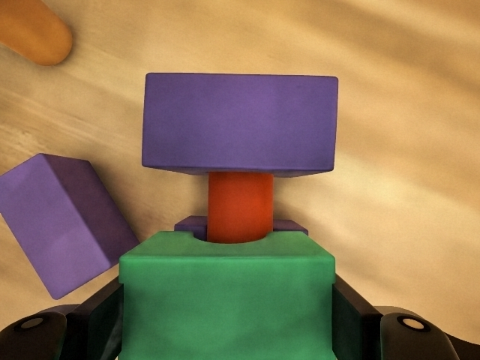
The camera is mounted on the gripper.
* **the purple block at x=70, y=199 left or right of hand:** Left
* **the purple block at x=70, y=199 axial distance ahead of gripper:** 0.7 inches
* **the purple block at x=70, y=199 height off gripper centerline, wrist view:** 1.4 inches up
